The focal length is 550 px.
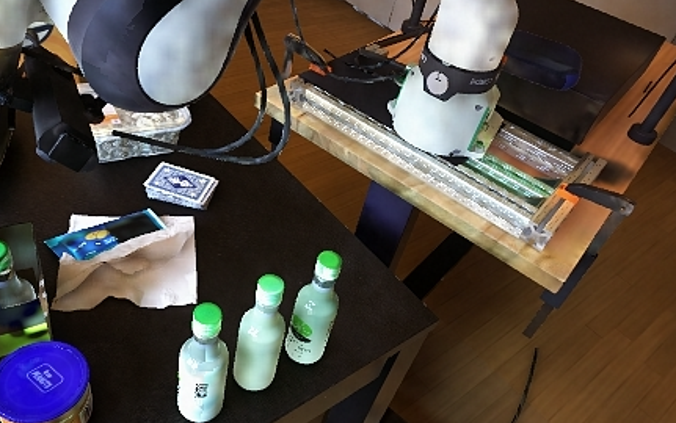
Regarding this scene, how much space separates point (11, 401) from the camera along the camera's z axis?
482 mm

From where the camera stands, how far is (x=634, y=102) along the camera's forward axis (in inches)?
50.90

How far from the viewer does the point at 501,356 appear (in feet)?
5.48

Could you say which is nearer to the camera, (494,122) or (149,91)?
(149,91)

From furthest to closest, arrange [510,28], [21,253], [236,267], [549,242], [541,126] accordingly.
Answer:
[541,126] → [549,242] → [510,28] → [236,267] → [21,253]

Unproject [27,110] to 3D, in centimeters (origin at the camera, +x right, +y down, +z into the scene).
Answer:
(-22.8, -7.4, 39.5)

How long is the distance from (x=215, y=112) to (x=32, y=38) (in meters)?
0.51

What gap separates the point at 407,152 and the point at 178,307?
0.44 m

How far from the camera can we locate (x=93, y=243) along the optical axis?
697 mm

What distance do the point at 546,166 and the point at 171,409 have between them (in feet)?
2.42

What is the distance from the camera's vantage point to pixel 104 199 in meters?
0.79

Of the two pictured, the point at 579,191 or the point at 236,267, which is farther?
the point at 579,191

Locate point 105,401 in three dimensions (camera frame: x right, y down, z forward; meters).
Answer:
(-0.247, 0.203, 0.565)

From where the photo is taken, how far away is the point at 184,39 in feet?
1.06

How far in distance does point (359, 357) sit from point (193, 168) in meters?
0.41

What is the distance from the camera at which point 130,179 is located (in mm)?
829

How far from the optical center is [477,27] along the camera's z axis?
77.6 centimetres
